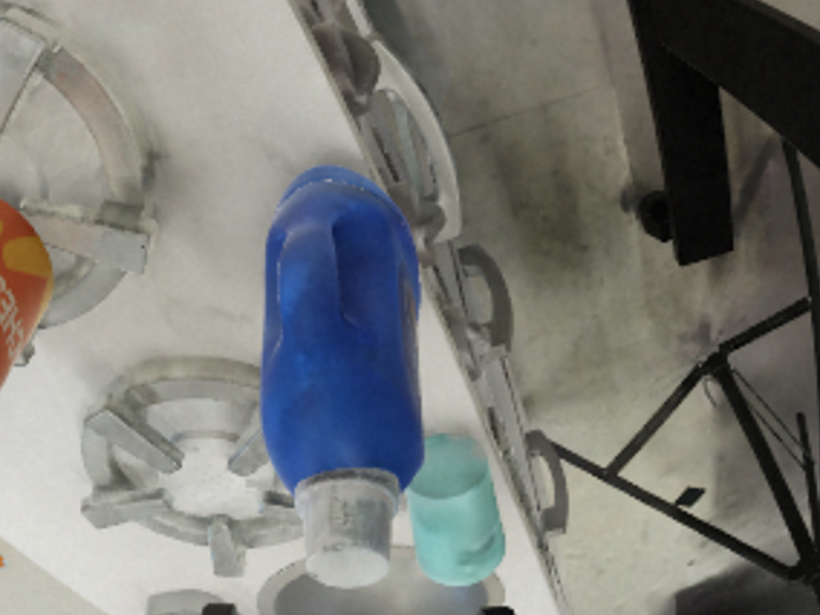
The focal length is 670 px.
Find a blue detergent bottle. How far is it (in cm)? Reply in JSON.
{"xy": [350, 290], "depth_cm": 17.7}
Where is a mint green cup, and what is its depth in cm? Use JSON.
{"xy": [443, 492], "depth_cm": 28.1}
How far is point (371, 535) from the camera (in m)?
0.14
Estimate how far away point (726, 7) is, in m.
0.34
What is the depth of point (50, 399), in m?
0.29
